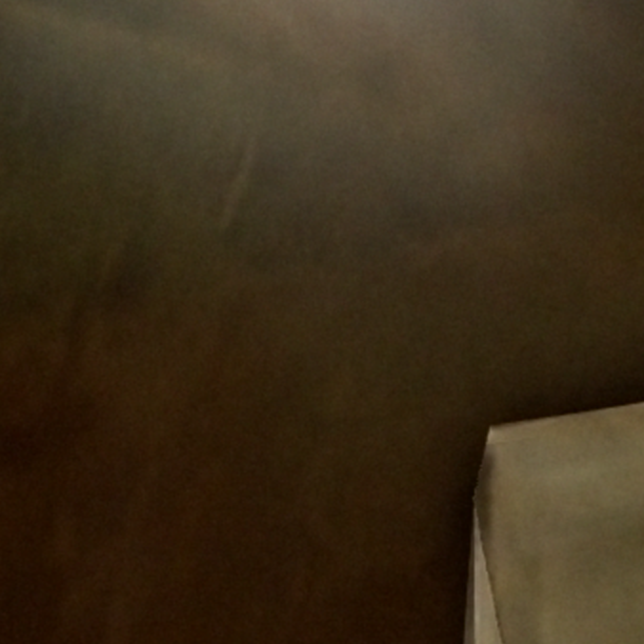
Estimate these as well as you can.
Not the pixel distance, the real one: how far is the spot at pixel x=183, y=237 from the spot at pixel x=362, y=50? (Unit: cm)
3.3

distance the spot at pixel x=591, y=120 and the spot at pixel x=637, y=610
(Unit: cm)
6.2

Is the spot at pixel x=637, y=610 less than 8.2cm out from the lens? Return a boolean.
false

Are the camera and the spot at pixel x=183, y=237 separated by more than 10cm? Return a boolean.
true

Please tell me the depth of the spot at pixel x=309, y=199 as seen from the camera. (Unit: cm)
19.5

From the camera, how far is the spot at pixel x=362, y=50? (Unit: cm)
19.6

